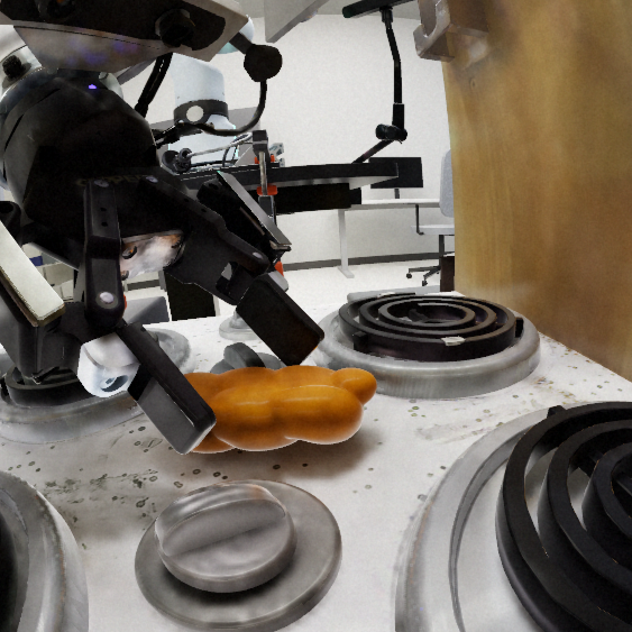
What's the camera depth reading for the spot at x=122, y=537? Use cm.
8.0 centimetres
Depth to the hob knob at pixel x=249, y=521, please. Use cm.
7.3 centimetres
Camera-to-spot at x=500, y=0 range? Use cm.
15.8 centimetres
